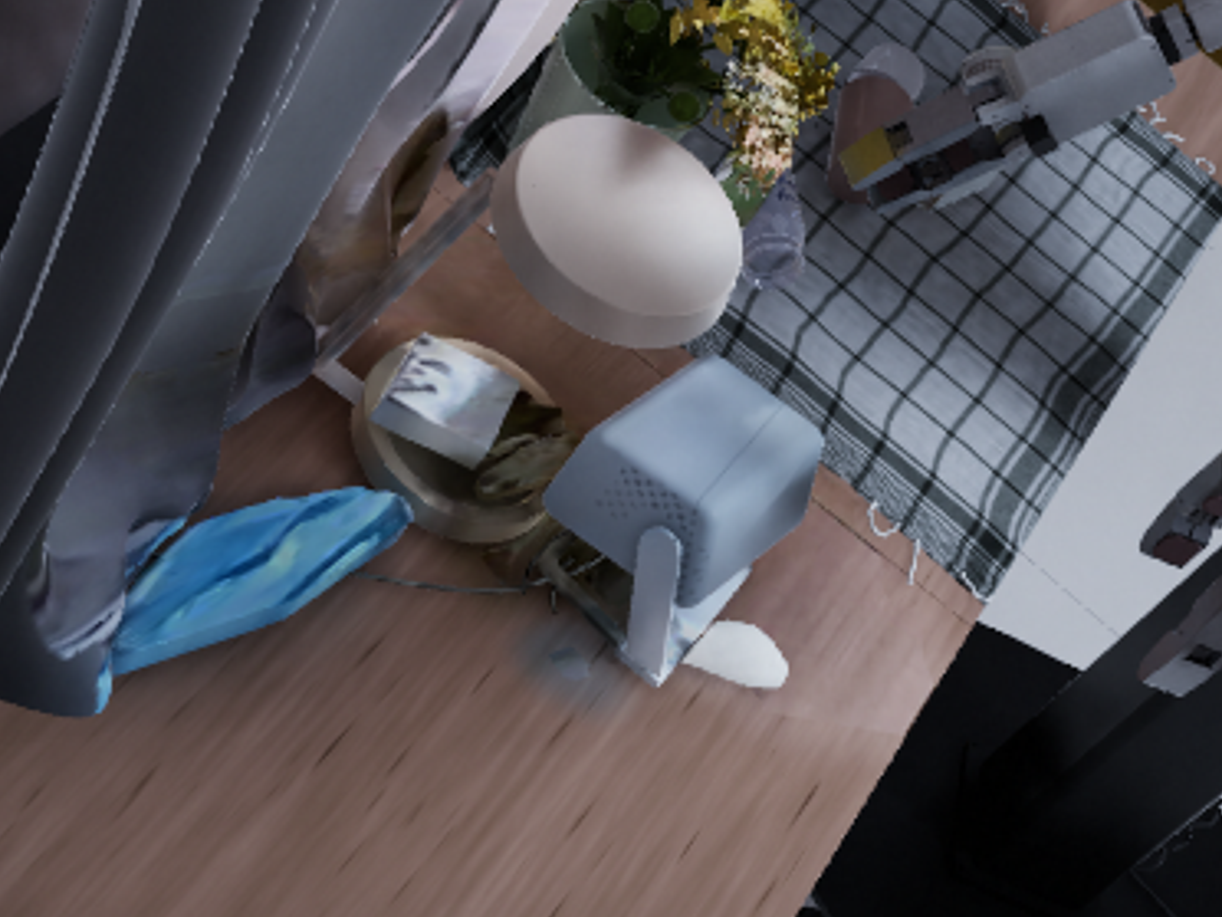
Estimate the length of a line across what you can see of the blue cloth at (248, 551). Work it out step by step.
Physical size ≈ 9.0 cm
Opposite edges: (234, 509), (272, 624)
Apparent size = √((272 − 234)² + (624 − 509)²) = 121 px
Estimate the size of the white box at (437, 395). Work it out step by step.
Physical size ≈ 9.2 cm
Opposite edges: (394, 374), (498, 426)
Apparent size = √((498 − 394)² + (426 − 374)²) = 116 px
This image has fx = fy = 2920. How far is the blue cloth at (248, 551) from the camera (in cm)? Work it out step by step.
Depth = focal length × physical size ÷ apparent size = 2920 × 9.0 ÷ 121 = 217.2 cm
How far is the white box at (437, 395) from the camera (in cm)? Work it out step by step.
Depth = focal length × physical size ÷ apparent size = 2920 × 9.2 ÷ 116 = 231.6 cm
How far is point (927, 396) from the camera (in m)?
2.684
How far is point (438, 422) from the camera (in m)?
2.281
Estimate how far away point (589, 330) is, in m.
2.141
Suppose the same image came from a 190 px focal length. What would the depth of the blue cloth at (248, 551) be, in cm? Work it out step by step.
Depth = focal length × physical size ÷ apparent size = 190 × 9.0 ÷ 121 = 14.1 cm
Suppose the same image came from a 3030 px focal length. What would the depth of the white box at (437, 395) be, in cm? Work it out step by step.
Depth = focal length × physical size ÷ apparent size = 3030 × 9.2 ÷ 116 = 240.3 cm
